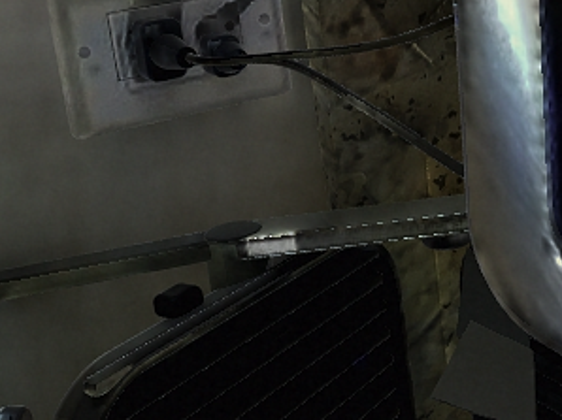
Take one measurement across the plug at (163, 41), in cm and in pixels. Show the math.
Actual span: about 3.1 cm
Opposite edges: (159, 15), (169, 78)
Span in the image = sqrt((169 - 159)^2 + (78 - 15)^2) = 64 px
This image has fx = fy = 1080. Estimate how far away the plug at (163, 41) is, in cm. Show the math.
Distance from the camera = focal length * actual span / span in the image = 1080 * 3.1 / 64 = 52.3 cm
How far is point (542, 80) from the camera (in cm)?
25.5
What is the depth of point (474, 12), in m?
0.271
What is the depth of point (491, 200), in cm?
28.5
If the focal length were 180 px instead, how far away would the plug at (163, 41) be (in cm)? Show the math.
Distance from the camera = focal length * actual span / span in the image = 180 * 3.1 / 64 = 8.7 cm
